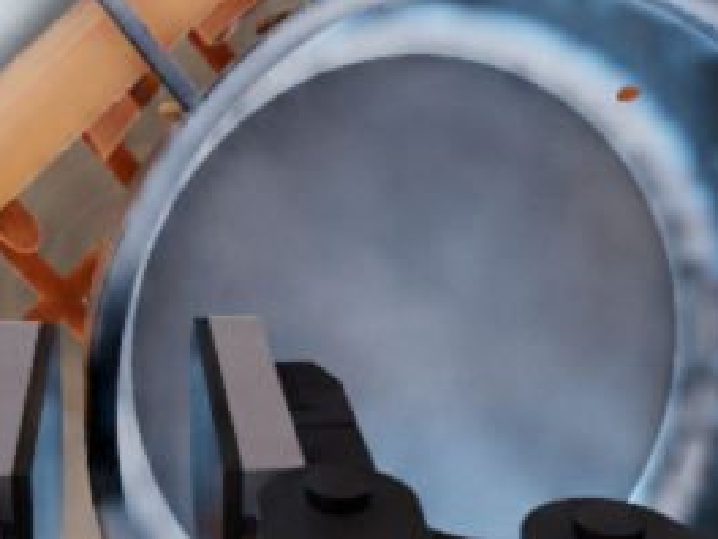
**I'd like to know which is nearer the camera: point (107, 469) or the metal pan at (651, 306).**
point (107, 469)

**Work out how far point (123, 529) is from the camera's viewpoint. [cm] Number only.**
16.3

**What depth would a depth sensor at the camera report for point (507, 96)? [cm] Number only.**
20.6

**How far off is point (518, 439) from whoever took this picture? [cm] Number only.**
21.2

